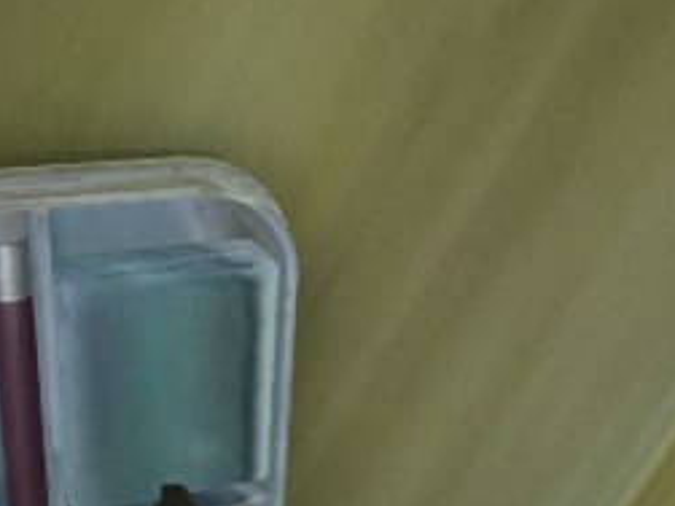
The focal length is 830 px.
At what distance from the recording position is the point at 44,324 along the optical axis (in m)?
0.126

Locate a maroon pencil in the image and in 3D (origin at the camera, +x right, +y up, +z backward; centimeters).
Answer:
[22, 367], at (-5.3, -1.9, -13.3)

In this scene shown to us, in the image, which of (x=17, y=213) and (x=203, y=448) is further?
(x=203, y=448)

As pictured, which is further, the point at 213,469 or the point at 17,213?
the point at 213,469

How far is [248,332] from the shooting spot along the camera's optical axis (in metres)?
0.142

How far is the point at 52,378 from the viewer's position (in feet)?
0.423

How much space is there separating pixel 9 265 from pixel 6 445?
0.034m

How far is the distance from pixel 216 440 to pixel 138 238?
0.039 m

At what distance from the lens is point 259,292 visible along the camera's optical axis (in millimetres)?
140

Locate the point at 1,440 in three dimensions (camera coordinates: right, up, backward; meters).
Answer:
(-0.060, -0.033, -0.140)

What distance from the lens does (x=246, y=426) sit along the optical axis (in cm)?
14.9

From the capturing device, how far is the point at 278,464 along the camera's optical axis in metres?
0.153

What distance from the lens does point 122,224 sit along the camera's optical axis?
0.462ft

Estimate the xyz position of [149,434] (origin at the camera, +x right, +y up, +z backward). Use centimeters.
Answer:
(-3.3, -3.2, -14.0)

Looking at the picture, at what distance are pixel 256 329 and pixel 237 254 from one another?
0.044ft

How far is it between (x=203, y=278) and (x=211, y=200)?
0.69 inches

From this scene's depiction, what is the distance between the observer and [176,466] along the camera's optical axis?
0.145 metres
